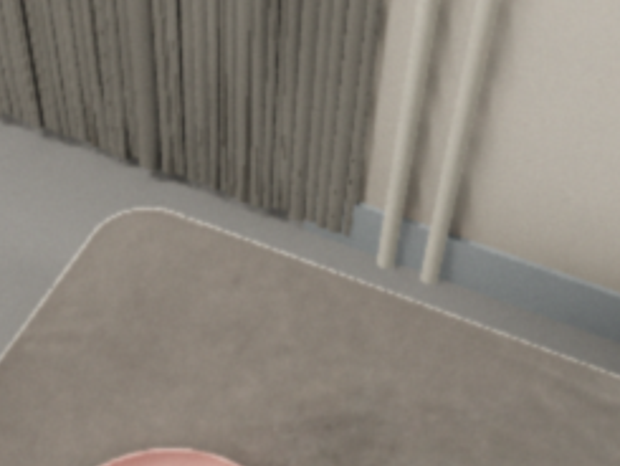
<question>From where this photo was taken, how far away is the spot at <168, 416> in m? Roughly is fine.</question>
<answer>0.9 meters</answer>
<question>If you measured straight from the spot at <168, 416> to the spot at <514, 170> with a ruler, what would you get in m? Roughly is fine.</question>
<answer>1.0 meters</answer>
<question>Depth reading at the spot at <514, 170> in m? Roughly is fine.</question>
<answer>1.8 meters</answer>
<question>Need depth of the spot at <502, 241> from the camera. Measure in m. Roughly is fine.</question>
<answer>1.9 meters</answer>
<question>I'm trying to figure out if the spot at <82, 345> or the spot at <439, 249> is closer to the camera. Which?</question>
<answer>the spot at <82, 345></answer>
